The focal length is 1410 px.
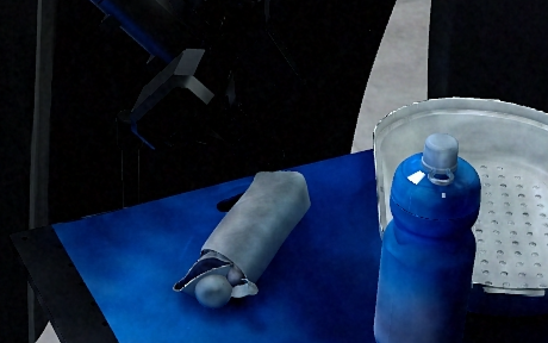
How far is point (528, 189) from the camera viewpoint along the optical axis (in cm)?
141.0

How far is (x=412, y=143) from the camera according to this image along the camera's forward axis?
1.444 meters

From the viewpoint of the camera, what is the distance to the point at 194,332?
1210mm

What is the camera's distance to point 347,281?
127.9 cm

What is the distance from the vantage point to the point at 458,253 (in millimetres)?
1115

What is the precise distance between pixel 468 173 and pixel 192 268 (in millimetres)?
272

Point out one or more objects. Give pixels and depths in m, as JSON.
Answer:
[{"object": "blue water bottle", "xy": [427, 336], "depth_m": 1.146}]

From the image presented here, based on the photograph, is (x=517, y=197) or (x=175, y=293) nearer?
(x=175, y=293)

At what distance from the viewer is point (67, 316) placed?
48.14 inches

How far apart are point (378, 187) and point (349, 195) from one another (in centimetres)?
8.5

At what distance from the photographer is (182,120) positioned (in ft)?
2.878

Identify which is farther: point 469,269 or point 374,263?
point 374,263

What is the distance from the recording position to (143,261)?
1.290 meters

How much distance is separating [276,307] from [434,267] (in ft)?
0.618

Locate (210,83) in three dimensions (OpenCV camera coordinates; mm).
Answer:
(-39, -54, 872)

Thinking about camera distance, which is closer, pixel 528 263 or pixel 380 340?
pixel 380 340

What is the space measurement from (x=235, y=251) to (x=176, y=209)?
0.480 feet

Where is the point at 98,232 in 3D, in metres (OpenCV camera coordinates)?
(-0.165, 0.058, 1.324)
